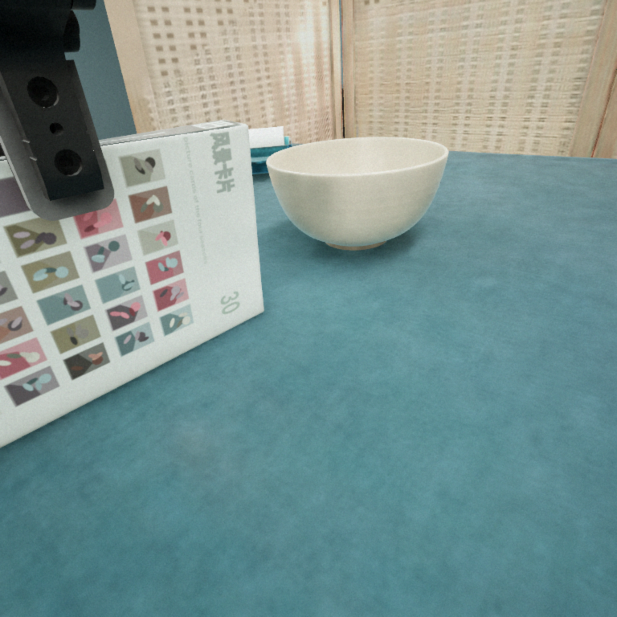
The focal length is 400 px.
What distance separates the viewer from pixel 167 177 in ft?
0.491

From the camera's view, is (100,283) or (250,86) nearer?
(100,283)

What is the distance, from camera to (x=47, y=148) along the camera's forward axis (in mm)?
99

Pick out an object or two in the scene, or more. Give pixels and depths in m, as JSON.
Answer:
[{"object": "beige bowl", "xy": [316, 185], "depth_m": 0.227}]

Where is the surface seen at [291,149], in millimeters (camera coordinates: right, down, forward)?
(-13, -119, 300)

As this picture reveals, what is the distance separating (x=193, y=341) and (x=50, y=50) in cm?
12.4

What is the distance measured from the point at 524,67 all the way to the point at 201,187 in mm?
731

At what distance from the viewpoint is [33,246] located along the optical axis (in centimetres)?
12.9

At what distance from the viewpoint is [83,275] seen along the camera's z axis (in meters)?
0.143

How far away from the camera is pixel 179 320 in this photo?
180 mm

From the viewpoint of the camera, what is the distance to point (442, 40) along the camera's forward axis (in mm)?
723

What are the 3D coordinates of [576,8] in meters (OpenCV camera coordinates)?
(0.395, -0.442, 0.591)

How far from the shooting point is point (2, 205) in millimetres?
119

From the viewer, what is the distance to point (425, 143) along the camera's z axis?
0.935ft

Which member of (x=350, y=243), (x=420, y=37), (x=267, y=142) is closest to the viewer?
(x=350, y=243)

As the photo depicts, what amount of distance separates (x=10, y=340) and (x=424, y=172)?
20.9 centimetres

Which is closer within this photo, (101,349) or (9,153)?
(9,153)

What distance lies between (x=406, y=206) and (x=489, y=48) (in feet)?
2.094
